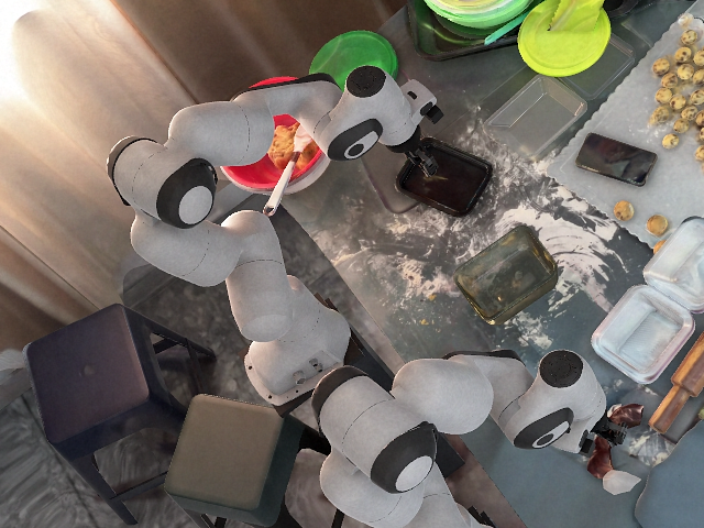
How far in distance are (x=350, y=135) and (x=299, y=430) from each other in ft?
3.063

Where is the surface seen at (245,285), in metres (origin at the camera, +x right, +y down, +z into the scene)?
(-0.188, 0.038, 2.993)

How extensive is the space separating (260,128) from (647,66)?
3.016ft

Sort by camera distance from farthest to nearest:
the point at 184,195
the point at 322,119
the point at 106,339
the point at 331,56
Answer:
the point at 106,339 → the point at 331,56 → the point at 322,119 → the point at 184,195

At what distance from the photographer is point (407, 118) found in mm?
3067

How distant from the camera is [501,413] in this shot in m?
2.777

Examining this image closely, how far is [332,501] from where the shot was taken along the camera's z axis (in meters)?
2.536

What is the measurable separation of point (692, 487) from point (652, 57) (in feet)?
2.950

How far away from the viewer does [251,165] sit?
3.533 meters

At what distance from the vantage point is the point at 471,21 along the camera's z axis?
11.231 ft

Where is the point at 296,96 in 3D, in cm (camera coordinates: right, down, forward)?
(-10.0, -30.1, 303.1)

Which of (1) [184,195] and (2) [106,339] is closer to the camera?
(1) [184,195]

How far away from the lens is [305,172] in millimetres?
3407

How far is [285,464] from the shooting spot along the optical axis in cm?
366.5

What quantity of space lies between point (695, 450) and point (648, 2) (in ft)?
3.158

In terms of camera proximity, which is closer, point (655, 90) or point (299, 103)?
point (299, 103)

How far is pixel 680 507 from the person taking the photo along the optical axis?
295.7cm
